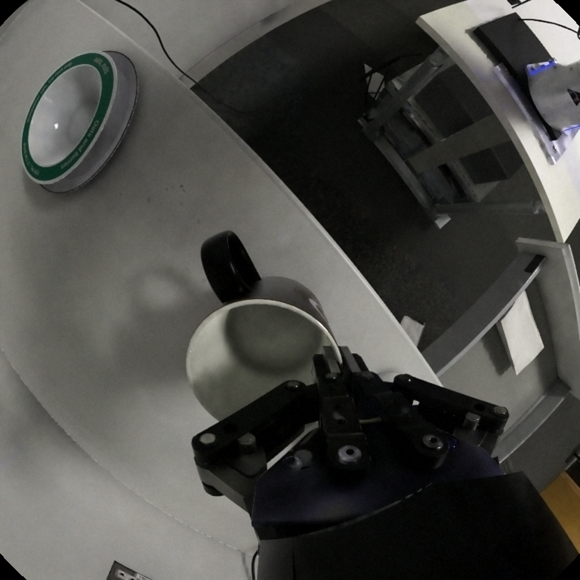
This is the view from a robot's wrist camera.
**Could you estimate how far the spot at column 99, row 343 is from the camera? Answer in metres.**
0.294

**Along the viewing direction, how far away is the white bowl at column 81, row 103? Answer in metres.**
0.212

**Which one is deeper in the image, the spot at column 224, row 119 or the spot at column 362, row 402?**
spot at column 224, row 119

